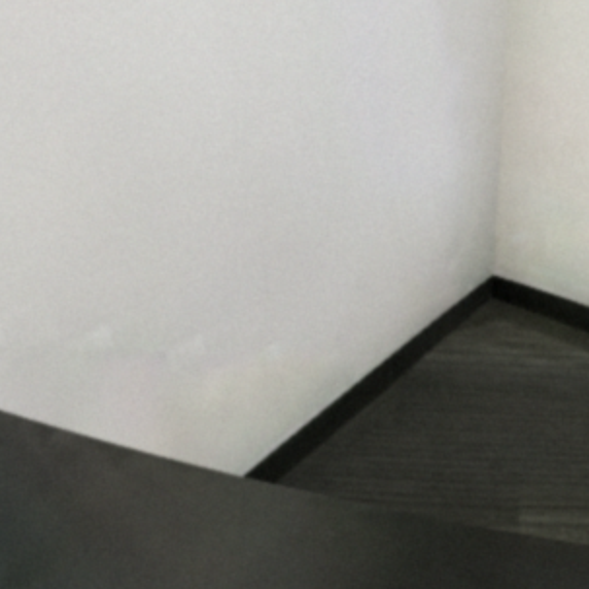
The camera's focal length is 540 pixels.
Can you tell how far the surface at column 302, row 0 is from the camera?
1) 6.9 feet
2) 4.6 feet
3) 3.1 feet
=> 3
Can you tell how far the surface at column 560, row 300 is from the camera?
1) 10.6 feet
2) 2.9 feet
3) 1.5 feet
4) 5.5 feet
=> 4
Can you tell how far the surface at column 191, row 125 is from the camera?
1) 1.5 feet
2) 0.7 feet
3) 2.9 feet
=> 3
Can you tell how far the surface at column 26, row 158 is from the camera?
1) 1.4 feet
2) 2.3 feet
3) 3.6 feet
=> 2
Can you tell how far the surface at column 362, row 387 is from the camera?
1) 4.7 feet
2) 9.3 feet
=> 1
Can you tell how far the surface at column 490, row 224 is from the camera?
1) 2.9 feet
2) 5.7 feet
3) 1.5 feet
4) 11.1 feet
=> 2
Estimate depth: the surface at column 409, row 156.
1) 8.2 feet
2) 4.3 feet
=> 2
